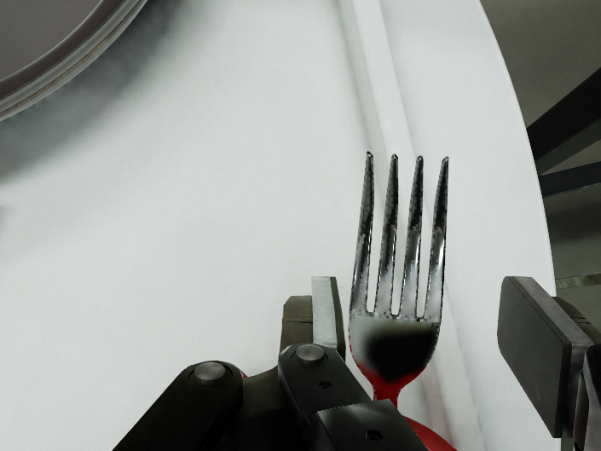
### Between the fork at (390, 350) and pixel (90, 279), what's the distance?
Around 15.8 centimetres, point to point.

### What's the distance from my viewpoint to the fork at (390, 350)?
The depth is 17.5 centimetres.

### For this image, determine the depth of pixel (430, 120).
29.9 centimetres.

